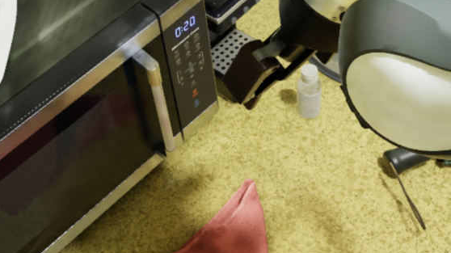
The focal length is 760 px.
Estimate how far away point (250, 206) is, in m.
1.035
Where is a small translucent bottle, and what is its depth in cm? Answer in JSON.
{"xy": [309, 105], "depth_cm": 111.3}
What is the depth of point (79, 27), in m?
0.929
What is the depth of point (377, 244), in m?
0.991
